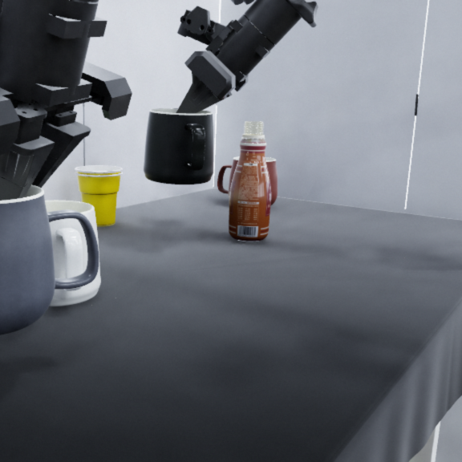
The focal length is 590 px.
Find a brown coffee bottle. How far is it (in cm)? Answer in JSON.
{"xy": [250, 208], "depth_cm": 81.2}
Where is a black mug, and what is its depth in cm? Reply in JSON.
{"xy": [173, 162], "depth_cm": 74.4}
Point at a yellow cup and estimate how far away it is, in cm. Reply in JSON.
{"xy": [89, 169], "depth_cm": 94.6}
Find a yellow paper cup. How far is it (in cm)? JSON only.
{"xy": [103, 188], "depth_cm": 89.4}
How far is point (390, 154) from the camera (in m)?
1.10
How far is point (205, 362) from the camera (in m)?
0.45
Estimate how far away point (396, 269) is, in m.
0.71
